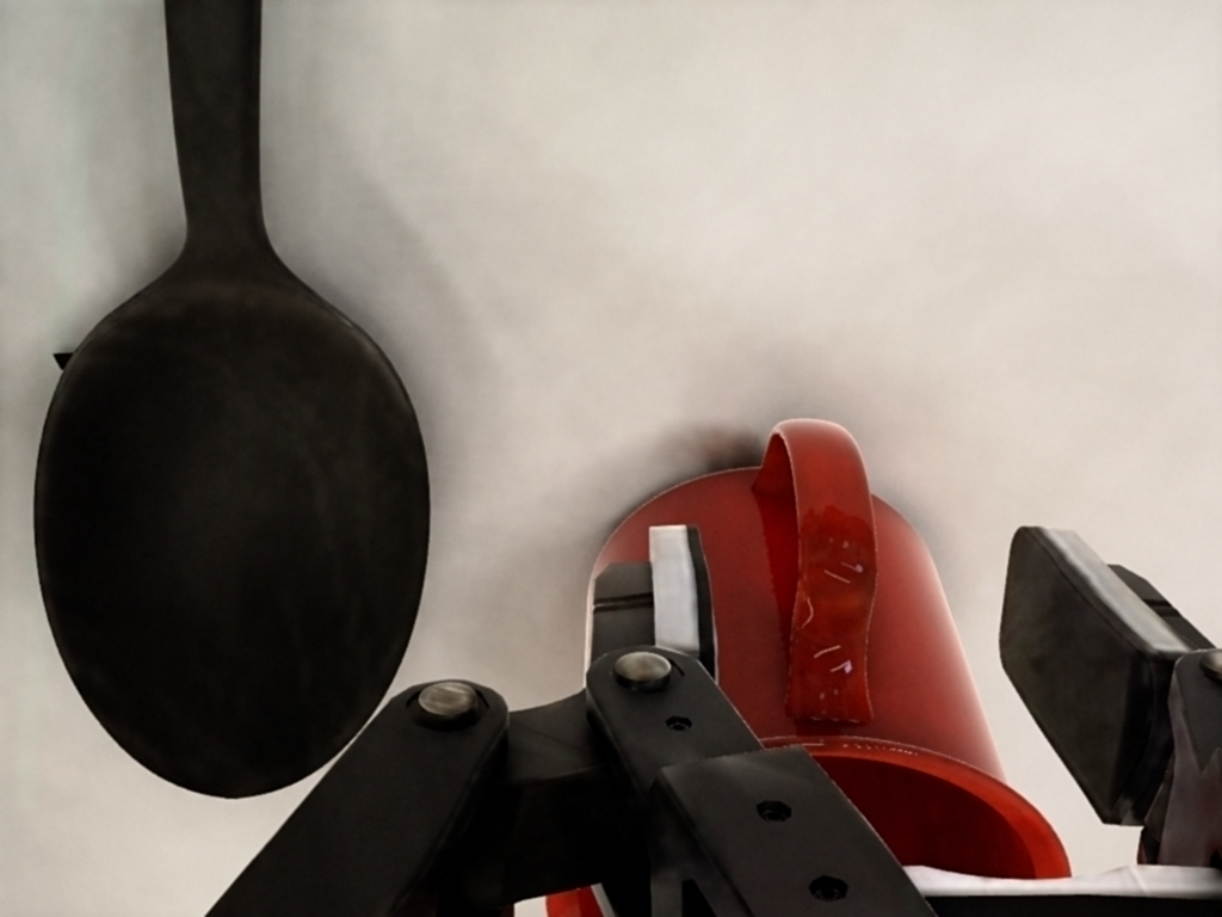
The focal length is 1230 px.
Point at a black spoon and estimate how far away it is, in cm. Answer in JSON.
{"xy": [245, 589], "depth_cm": 26.1}
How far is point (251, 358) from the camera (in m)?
0.242
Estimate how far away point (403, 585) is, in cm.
24.6
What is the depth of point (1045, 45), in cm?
20.6
